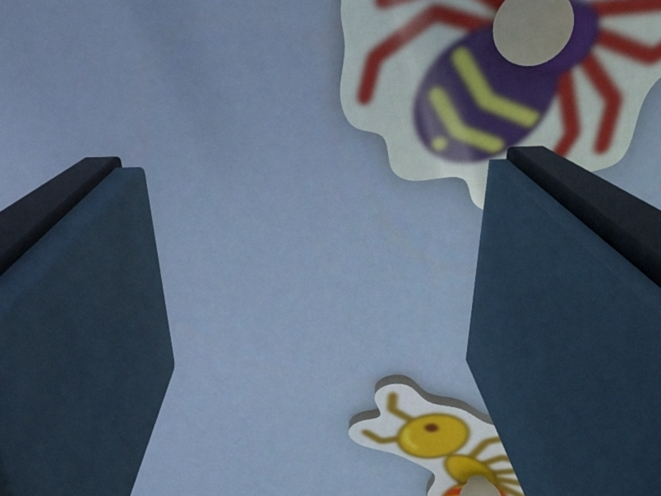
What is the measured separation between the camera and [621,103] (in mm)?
105

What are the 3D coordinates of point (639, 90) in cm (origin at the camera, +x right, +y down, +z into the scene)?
(5.6, -2.8, 10.4)

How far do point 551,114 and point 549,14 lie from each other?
0.080 ft

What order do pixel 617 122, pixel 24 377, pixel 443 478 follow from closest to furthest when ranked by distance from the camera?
1. pixel 24 377
2. pixel 617 122
3. pixel 443 478

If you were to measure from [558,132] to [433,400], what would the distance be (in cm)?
8.0

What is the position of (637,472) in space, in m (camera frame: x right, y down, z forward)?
(0.020, 0.014, 0.037)

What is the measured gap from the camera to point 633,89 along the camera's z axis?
0.104 m

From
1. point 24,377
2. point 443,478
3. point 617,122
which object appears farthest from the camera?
point 443,478

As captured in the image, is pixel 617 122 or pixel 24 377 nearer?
pixel 24 377

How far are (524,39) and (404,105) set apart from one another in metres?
0.026

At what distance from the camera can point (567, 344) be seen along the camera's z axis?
0.046 meters

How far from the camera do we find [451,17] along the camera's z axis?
9.9 cm

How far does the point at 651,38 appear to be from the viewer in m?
0.099

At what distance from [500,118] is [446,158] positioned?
0.013 meters

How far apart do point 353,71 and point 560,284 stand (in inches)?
2.76

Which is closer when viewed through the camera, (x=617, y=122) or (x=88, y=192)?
(x=88, y=192)

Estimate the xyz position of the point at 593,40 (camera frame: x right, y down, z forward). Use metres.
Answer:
(0.046, -0.036, 0.100)

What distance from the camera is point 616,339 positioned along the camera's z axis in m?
0.039

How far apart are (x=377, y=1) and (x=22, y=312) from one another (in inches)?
3.29

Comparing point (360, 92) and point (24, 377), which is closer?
point (24, 377)

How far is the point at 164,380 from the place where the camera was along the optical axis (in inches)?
2.75

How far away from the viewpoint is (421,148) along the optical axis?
0.113m

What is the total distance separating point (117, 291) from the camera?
54 mm
